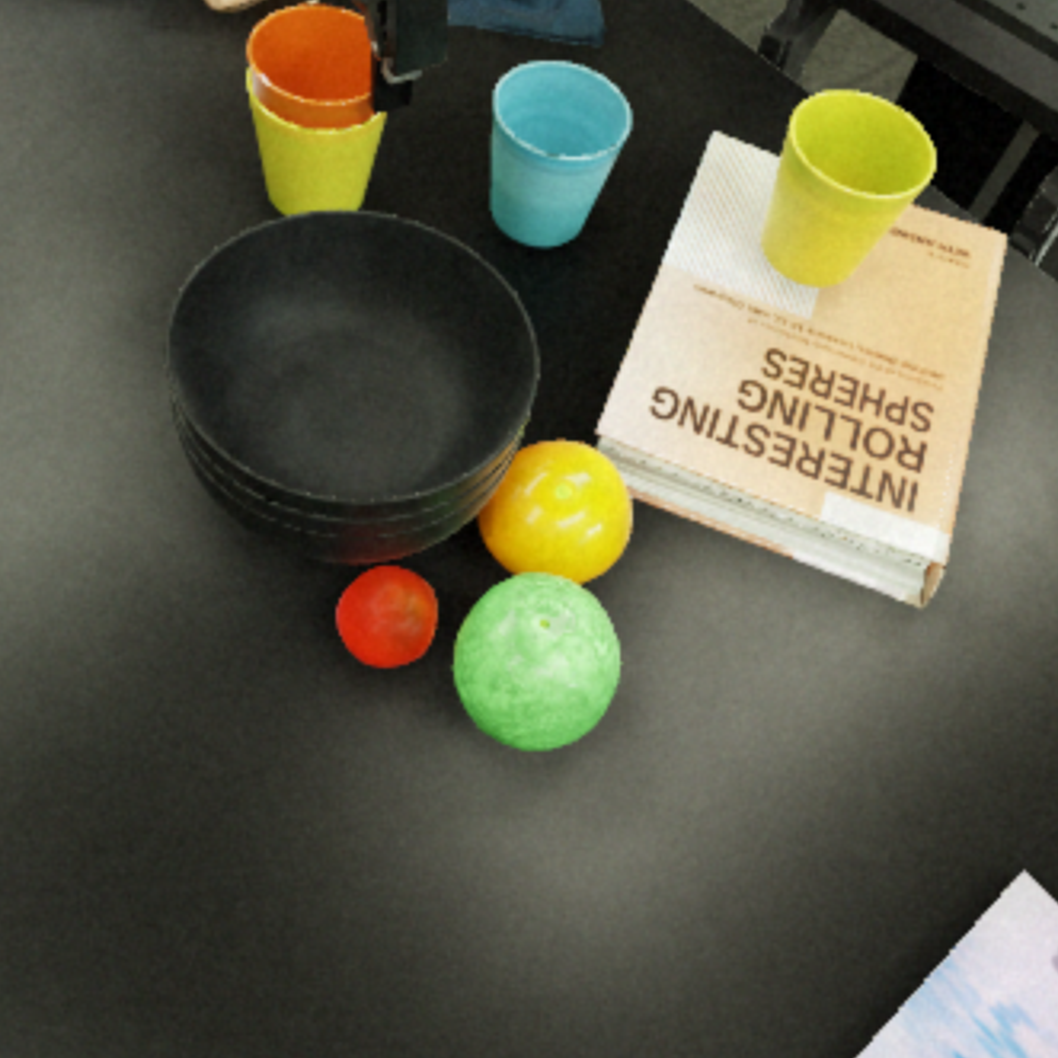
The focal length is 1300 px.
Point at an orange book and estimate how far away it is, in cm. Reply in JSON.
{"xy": [714, 359], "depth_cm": 69.1}
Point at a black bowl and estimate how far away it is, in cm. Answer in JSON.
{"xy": [365, 362], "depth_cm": 66.7}
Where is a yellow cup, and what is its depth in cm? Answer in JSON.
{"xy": [855, 142], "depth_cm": 70.8}
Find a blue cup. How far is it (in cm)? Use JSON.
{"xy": [580, 113], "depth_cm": 75.4}
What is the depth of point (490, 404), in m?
0.64
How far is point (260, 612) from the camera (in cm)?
62.6
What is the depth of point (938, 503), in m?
0.66
